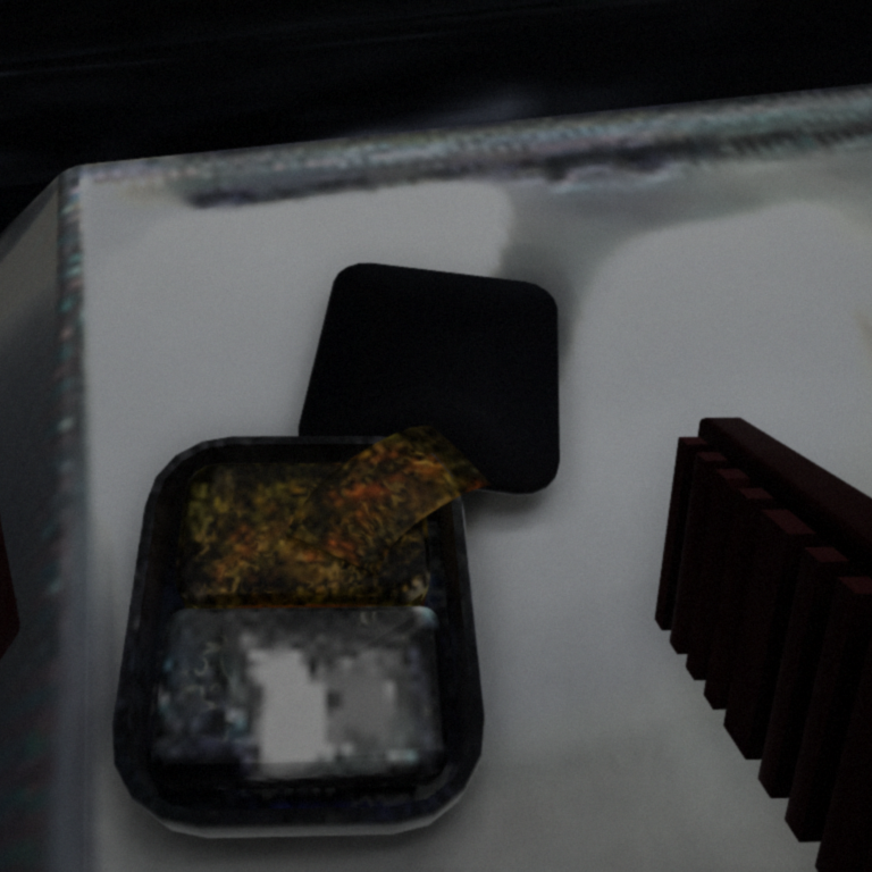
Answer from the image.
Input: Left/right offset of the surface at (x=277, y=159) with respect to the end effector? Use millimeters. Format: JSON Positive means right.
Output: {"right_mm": -12}
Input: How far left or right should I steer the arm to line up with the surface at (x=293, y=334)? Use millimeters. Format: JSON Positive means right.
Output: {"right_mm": -8}
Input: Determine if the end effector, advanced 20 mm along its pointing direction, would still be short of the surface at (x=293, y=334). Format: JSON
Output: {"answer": true}
